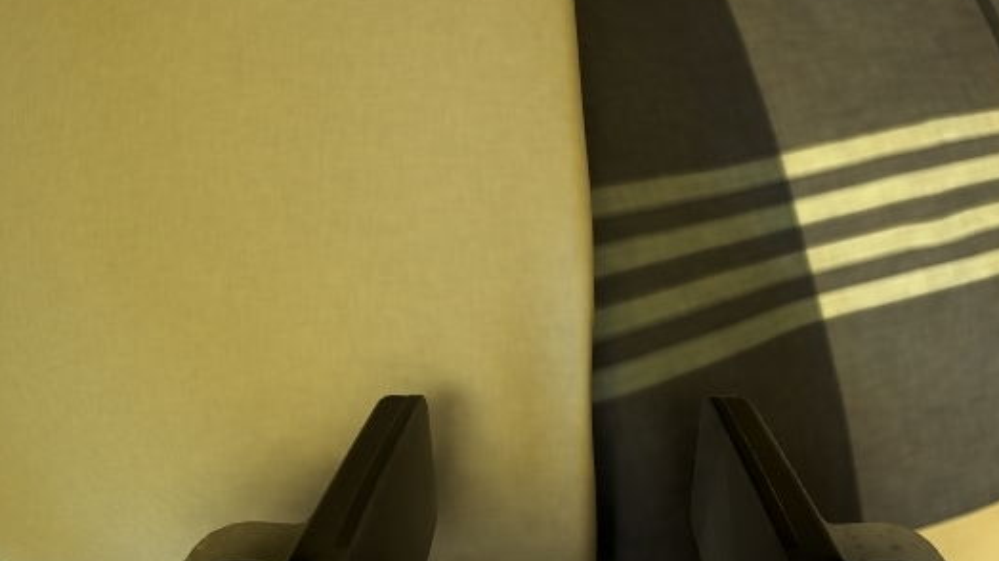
| finger-to-point [262, 260] gap | 2.7 inches |
| point [302, 260] lateral side vs the fingertips | left |
| sideways offset of point [688, 113] from fingertips | 1.1 inches to the right |
| in-hand camera vertical offset from the gripper axis to point [688, 113] | 2.0 inches up |
| measured depth of point [688, 113] | 4.9 inches |
